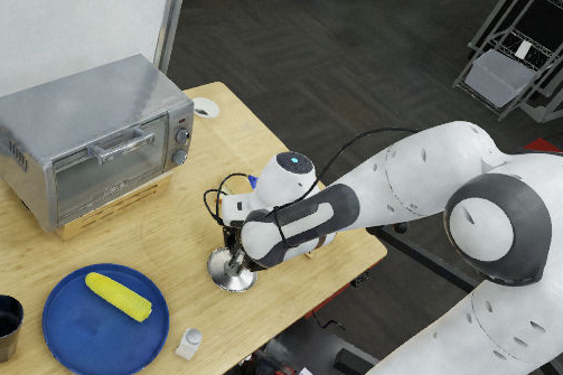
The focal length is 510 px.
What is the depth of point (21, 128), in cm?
94.7
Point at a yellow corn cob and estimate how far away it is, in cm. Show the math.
Location: (131, 307)
Edges: (86, 276), (149, 314)
Size in the image = √((149 − 86)² + (314 − 276)²) = 74 px
True size ≈ 14.9 cm
Distance = focal length × true size / size in the image = 510 × 14.9 / 74 = 102.7 cm
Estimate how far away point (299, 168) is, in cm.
88.8
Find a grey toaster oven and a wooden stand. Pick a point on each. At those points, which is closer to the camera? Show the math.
Grey toaster oven: pixel (50, 169), depth ≈ 92.2 cm
Wooden stand: pixel (148, 188), depth ≈ 121.1 cm
Depths: 92.2 < 121.1
Answer: grey toaster oven
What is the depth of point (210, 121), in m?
1.506
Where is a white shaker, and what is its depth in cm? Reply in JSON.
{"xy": [186, 350], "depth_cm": 97.9}
